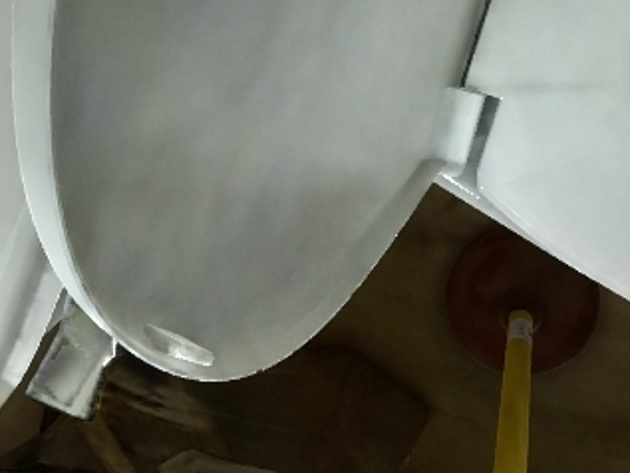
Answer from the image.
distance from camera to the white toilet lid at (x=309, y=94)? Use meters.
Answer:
0.430 meters.
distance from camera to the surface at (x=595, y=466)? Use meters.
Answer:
1.165 meters.
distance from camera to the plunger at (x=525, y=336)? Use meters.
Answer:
0.991 meters.
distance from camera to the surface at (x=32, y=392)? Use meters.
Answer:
0.405 meters.
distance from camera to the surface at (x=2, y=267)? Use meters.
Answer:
0.321 meters.
